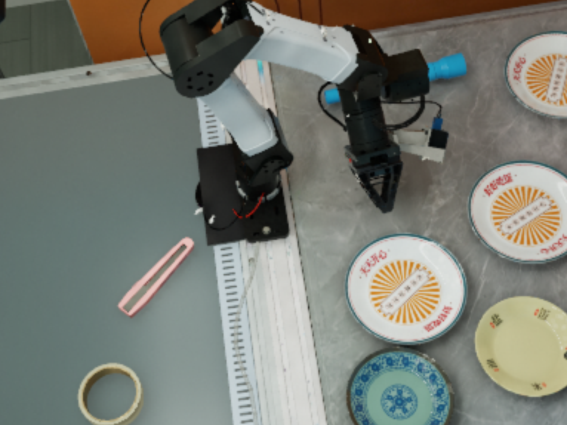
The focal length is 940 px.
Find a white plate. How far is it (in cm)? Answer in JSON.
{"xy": [394, 289], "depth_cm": 139.0}
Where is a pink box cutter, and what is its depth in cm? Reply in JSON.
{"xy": [148, 285], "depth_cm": 142.8}
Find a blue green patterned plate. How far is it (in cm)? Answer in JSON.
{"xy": [418, 390], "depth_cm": 131.3}
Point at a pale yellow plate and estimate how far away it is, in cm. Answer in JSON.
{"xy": [521, 350], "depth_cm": 132.7}
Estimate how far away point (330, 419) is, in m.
1.310
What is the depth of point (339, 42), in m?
1.235
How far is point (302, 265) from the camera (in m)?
1.434
